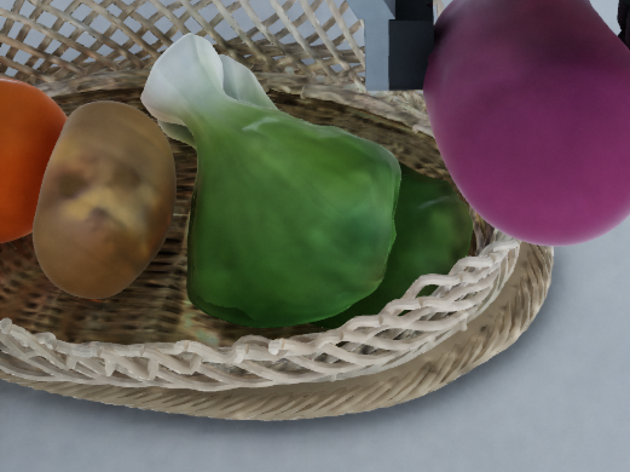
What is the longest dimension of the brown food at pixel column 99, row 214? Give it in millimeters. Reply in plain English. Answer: Around 83 mm long.
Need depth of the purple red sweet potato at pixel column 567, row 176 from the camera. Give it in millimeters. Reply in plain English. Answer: Somewhere near 209 mm.
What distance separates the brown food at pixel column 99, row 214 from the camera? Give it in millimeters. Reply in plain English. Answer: Close to 454 mm.
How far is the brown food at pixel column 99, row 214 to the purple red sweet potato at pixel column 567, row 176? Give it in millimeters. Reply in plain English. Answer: approx 293 mm
